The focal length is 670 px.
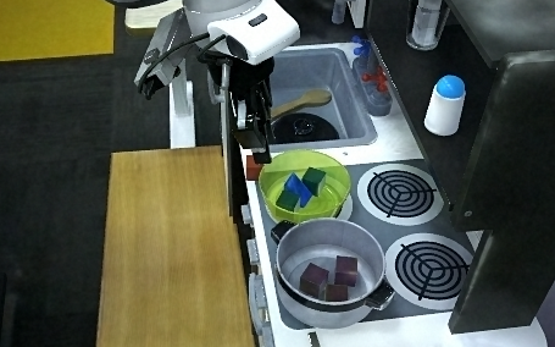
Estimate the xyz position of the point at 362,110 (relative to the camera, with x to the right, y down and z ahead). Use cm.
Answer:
(13.3, -9.8, 104.0)

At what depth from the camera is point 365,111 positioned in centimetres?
103.8

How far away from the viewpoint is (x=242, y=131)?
0.750 meters

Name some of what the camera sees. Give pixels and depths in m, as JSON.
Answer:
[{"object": "clear container", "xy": [421, 21], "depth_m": 0.763}, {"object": "purple block", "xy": [310, 276], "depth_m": 0.775}, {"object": "white bottle", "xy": [443, 125], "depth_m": 0.673}, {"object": "green block", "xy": [310, 177], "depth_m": 0.891}]

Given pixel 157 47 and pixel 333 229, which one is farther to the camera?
pixel 333 229

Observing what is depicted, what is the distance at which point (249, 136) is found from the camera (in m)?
0.763

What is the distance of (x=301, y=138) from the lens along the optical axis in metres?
1.074

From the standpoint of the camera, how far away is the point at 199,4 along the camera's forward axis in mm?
679

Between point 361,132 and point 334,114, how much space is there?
0.135 meters

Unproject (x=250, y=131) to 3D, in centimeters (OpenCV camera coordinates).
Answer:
(-3.0, -4.7, 75.1)

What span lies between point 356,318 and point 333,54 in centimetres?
54.8

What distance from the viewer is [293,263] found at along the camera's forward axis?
0.818 meters

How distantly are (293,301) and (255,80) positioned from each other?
249mm

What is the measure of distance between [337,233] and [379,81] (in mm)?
301

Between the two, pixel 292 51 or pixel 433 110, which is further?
pixel 292 51

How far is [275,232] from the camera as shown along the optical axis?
783 millimetres

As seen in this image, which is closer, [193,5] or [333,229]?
[193,5]

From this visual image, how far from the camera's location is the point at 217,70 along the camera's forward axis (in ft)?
2.429
